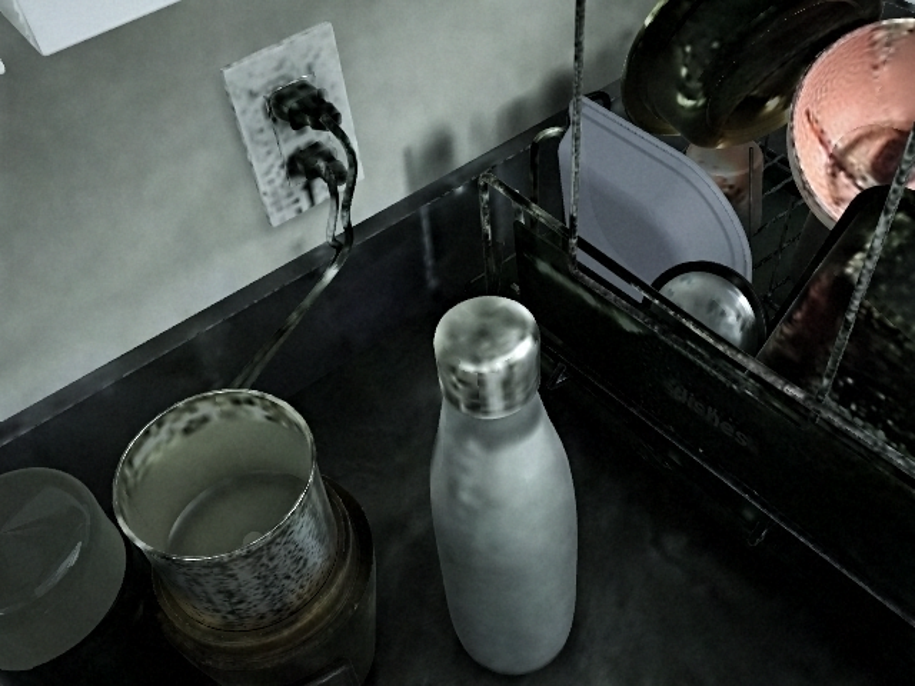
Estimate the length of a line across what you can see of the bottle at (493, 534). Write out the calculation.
Real span: about 6.8 cm
Endpoints: (436, 538), (577, 530)
Span in pixels = sqrt((577 - 436)^2 + (538 - 530)^2) = 141 px
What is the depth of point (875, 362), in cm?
39.1
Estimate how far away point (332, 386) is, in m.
0.679
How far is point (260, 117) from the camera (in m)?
0.538
